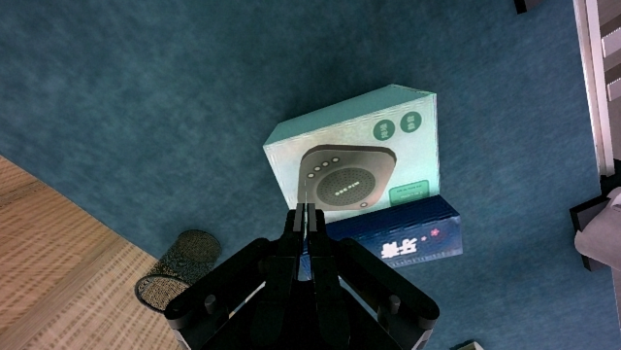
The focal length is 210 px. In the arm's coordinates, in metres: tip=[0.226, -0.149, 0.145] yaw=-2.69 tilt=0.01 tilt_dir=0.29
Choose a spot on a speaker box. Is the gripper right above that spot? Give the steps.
Speaker box: pixel (387, 146)
Where the gripper would land: (307, 187)
Offset right in the image ≈ 0.077 m
Offset up in the image ≈ 0.046 m
Image right, in the arm's axes = (cos(yaw), sin(yaw)) = (cos(-2.69), sin(-2.69)) = (-0.900, -0.436)
Image up, in the arm's axes = (-sin(yaw), cos(yaw)) = (0.436, -0.900)
Move = offset right × image right + offset up × image up = 0.077 × (-0.900, -0.436) + 0.046 × (0.436, -0.900) = (-0.049, -0.075) m
Goal = tip + move = (0.226, -0.149) + (-0.049, -0.075) = (0.177, -0.224) m
Length of the move = √((-0.049)² + (-0.075)²) = 0.090 m
Lined up (within 0.02 m)? 0.090 ≥ 0.02, so no
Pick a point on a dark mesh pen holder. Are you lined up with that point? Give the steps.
Dark mesh pen holder: pixel (213, 245)
Where the gripper would land: (307, 187)
Offset right in the image ≈ -0.169 m
Offset up in the image ≈ -0.166 m
Image right, in the arm's axes = (cos(yaw), sin(yaw)) = (cos(-2.69), sin(-2.69)) = (-0.900, -0.436)
Image up, in the arm's axes = (-sin(yaw), cos(yaw)) = (0.436, -0.900)
Move = offset right × image right + offset up × image up = -0.169 × (-0.900, -0.436) + (-0.166) × (0.436, -0.900) = (0.080, 0.223) m
Goal = tip + move = (0.226, -0.149) + (0.080, 0.223) = (0.306, 0.074) m
Length of the move = √(0.080² + 0.223²) = 0.237 m
Lined up (within 0.02 m)? 0.237 ≥ 0.02, so no
